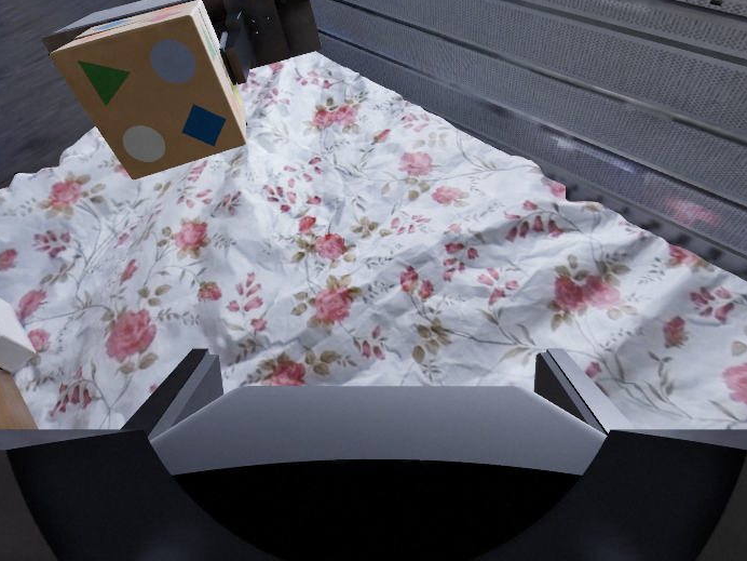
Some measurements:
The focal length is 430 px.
need to line up on the spot at (274, 7), how much each way
Measure in centimeters. A rough figure will do. -> 6 cm left, 12 cm up
need to line up on the toy cube at (153, 88), how much each way
Measure in centimeters. A rough figure will do. -> 8 cm left, 7 cm up
need to line up on the spot at (162, 89), how much each way
Measure in centimeters. A rough figure will do. -> 8 cm left, 7 cm up
need to line up on the spot at (227, 75), how much each way
Measure in centimeters. A rough figure will do. -> 7 cm left, 8 cm up
